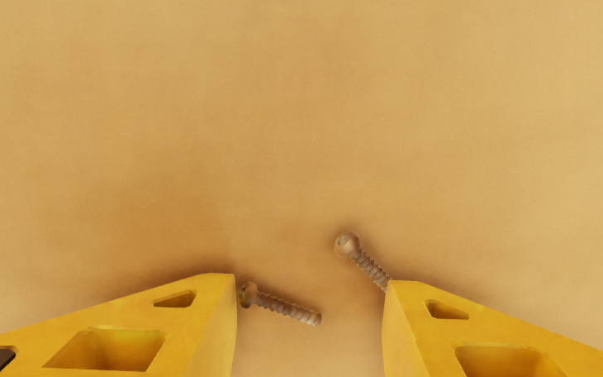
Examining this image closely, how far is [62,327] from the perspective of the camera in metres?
0.074

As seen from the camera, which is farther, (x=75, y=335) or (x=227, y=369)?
(x=227, y=369)

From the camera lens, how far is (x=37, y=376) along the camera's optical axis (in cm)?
6.3

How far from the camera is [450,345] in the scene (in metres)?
0.072

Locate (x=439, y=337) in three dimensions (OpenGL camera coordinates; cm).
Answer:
(1.7, -1.8, -7.4)

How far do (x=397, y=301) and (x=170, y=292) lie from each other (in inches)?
1.28

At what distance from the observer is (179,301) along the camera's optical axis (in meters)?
0.086

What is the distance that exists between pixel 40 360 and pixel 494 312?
57 mm

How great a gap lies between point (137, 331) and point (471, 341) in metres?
0.041

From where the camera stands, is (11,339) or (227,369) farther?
(227,369)

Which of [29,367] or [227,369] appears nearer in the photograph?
[29,367]

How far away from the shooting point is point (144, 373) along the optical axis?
6.4 centimetres

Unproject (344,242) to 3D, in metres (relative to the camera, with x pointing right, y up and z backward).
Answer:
(0.007, -0.008, -0.089)

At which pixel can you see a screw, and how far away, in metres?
(261, 299), 0.096 metres

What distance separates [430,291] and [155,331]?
0.129 ft

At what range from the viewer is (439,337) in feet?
0.242

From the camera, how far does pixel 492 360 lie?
0.244ft

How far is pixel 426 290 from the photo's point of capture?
3.45 inches
